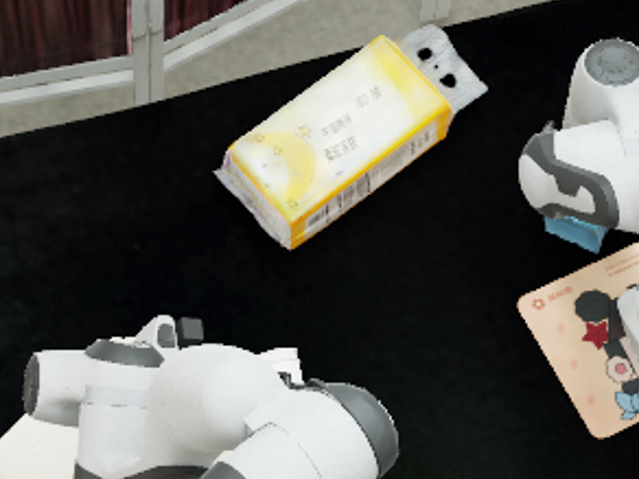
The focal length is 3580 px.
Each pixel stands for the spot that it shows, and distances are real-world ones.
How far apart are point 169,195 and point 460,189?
362 mm

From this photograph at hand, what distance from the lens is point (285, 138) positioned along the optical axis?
4.393 m

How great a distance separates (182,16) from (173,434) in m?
1.376

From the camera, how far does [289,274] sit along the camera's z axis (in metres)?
4.409

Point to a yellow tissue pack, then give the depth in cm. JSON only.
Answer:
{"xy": [338, 158], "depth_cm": 438.4}

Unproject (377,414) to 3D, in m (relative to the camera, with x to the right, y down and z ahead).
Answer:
(0.058, 0.175, 3.588)

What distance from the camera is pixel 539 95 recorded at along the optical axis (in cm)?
451.9

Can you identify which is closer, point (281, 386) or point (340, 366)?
point (281, 386)

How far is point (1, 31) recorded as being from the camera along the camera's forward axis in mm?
4860

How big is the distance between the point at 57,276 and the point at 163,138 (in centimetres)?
22.6

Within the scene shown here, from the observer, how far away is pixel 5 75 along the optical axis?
496.0cm

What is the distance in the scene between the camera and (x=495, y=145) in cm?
448.8

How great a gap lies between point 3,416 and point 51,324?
13.2cm

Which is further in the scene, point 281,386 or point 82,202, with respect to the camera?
point 82,202

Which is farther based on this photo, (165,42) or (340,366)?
(165,42)

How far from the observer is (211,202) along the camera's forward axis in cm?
444.5

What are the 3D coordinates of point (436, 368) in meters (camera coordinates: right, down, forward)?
(0.143, 0.157, 4.364)

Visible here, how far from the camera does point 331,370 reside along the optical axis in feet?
14.300
